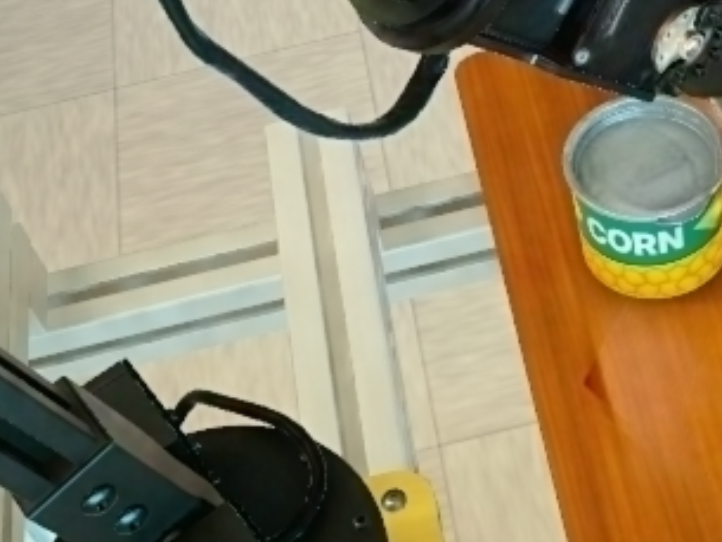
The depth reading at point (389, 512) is 0.521 metres.
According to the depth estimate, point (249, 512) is 0.437 metres from the camera.
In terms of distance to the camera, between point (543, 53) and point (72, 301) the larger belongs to point (72, 301).
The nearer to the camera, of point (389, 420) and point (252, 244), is point (389, 420).
